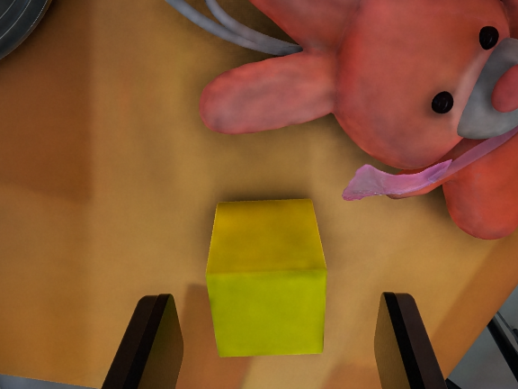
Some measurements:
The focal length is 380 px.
- how far ahead along the gripper direction is pixel (125, 86)
Tell me briefly.
- Looks like 2.7 cm.
- Is the tool tip left of pixel (125, 86)? (yes/no)
- No.
- Robot, how far up or down in your own frame do you need to shift to line up with pixel (125, 86)? Tell me briefly.
- A correction of 5.0 cm up.
